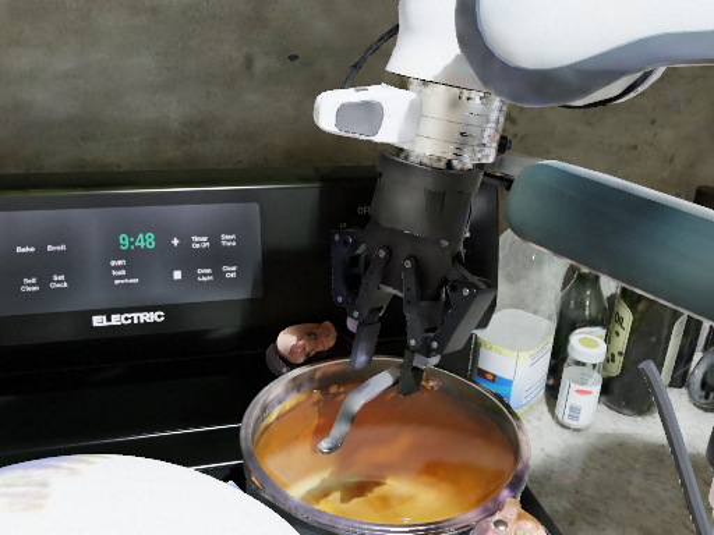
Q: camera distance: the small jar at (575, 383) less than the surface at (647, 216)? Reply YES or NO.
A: NO.
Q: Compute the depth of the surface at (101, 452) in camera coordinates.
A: 79.6cm.
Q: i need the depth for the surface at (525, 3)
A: 38.8cm.
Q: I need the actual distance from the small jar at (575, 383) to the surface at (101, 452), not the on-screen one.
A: 53.2cm.
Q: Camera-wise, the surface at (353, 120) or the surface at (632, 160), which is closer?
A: The surface at (353, 120).
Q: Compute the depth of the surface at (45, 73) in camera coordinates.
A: 74.7cm.
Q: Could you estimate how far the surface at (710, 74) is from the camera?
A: 96.5cm.
